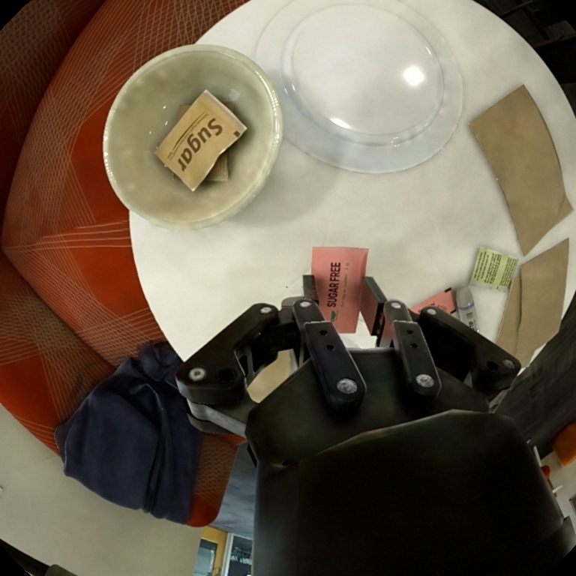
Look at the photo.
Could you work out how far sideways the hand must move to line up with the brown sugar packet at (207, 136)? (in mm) 92 mm left
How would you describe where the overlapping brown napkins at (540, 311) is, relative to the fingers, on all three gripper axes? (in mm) 316 mm right, 62 mm down and 62 mm forward
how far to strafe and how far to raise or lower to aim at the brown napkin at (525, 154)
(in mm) 215 mm right and 126 mm up
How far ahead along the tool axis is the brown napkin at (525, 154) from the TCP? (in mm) 66 mm
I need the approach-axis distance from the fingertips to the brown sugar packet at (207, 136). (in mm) 47 mm
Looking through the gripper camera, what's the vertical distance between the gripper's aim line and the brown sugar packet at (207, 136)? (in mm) 103 mm up
